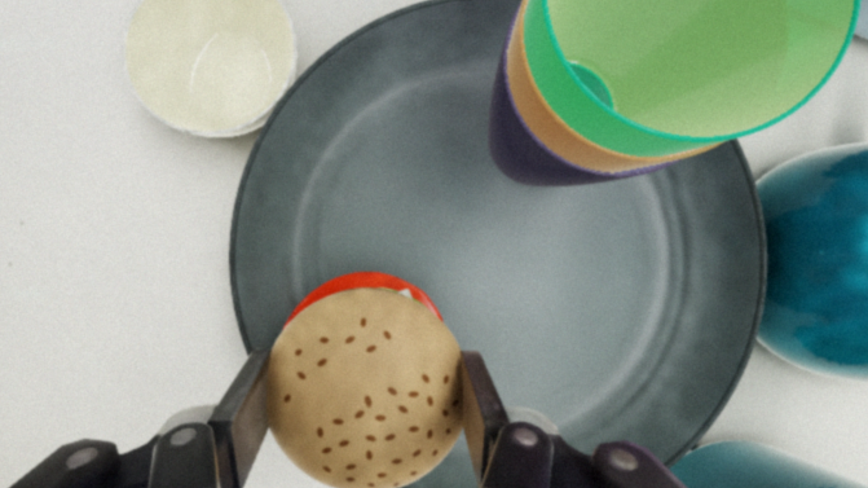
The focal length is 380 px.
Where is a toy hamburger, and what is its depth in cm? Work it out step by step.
Pixel: (374, 417)
Endpoints: (266, 382), (462, 382)
Apparent size = 462 - 266 = 196 px
Real size: about 6.1 cm
Distance from the camera = focal length * real size / apparent size = 380 * 6.1 / 196 = 11.8 cm
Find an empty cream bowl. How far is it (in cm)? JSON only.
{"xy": [228, 51], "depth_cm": 21.5}
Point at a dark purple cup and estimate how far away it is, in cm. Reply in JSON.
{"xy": [510, 150], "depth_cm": 15.8}
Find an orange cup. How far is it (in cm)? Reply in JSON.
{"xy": [550, 136], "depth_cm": 12.4}
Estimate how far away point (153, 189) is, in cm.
21.7
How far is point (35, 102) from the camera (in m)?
0.220
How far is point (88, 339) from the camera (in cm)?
21.4
